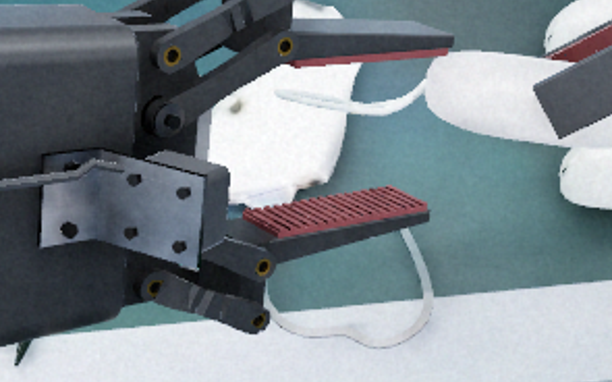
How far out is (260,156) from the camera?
66.9cm

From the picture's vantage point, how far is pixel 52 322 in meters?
0.41

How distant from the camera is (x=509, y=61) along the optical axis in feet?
1.79

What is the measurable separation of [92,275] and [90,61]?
0.214ft

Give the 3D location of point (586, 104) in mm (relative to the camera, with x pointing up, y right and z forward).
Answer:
(32, 105, 514)

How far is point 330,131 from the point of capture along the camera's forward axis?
0.68m

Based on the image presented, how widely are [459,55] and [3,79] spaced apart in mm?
226

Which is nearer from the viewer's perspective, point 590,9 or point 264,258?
point 264,258

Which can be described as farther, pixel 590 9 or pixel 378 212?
pixel 590 9

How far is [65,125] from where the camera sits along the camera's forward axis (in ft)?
1.29

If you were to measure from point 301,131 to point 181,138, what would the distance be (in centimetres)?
24.8

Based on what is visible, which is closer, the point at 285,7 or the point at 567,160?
the point at 285,7

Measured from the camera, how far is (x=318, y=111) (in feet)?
2.24

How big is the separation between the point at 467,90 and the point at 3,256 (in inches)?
8.23

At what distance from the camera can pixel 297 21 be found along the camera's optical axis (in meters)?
0.47

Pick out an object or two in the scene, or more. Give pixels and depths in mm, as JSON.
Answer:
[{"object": "grey rubber band", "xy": [335, 331], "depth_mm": 621}]

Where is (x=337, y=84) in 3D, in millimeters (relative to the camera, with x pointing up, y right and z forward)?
(53, 15, 689)

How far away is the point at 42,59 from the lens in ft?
1.25
